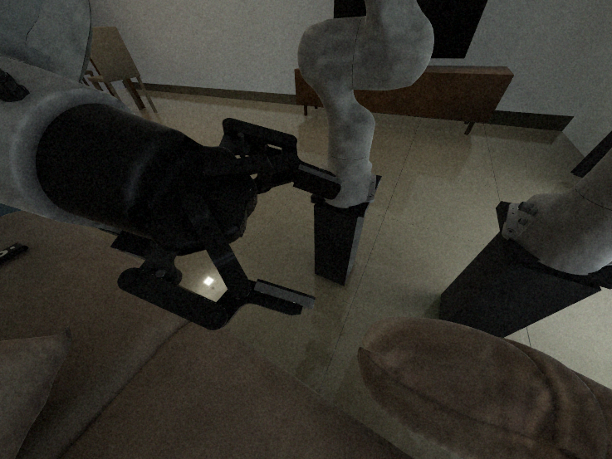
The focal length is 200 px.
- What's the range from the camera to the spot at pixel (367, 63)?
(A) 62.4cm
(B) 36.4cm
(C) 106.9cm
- B
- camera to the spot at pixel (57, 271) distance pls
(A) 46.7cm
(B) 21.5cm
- A
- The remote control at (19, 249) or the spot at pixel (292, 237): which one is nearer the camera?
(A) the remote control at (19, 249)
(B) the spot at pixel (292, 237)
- A
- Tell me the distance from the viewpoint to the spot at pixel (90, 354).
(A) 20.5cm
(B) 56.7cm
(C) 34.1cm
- C
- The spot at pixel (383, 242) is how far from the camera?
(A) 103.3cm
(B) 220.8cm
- A
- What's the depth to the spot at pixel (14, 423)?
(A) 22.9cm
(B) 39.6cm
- A
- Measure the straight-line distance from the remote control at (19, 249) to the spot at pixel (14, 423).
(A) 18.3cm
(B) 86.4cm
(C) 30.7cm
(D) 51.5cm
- D
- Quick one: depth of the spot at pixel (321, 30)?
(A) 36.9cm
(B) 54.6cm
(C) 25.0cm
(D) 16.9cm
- A
